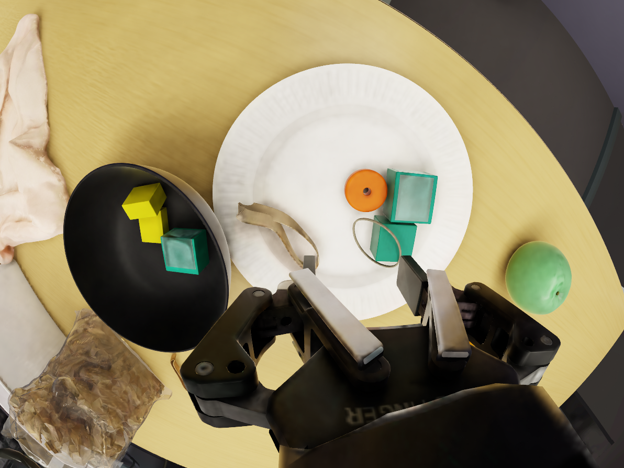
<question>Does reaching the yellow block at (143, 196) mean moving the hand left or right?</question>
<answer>Left, no doubt.</answer>
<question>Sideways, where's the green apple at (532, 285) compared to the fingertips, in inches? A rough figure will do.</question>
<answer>Should be 7 inches right.</answer>
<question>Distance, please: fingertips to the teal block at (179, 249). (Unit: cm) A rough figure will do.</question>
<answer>Roughly 15 centimeters.</answer>
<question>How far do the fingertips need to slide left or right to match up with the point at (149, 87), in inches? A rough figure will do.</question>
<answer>7 inches left to line up with the point at (149, 87).</answer>
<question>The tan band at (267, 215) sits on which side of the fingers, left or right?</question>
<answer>The tan band at (267, 215)? left.</answer>
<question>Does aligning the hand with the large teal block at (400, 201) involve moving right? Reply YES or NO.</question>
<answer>YES</answer>
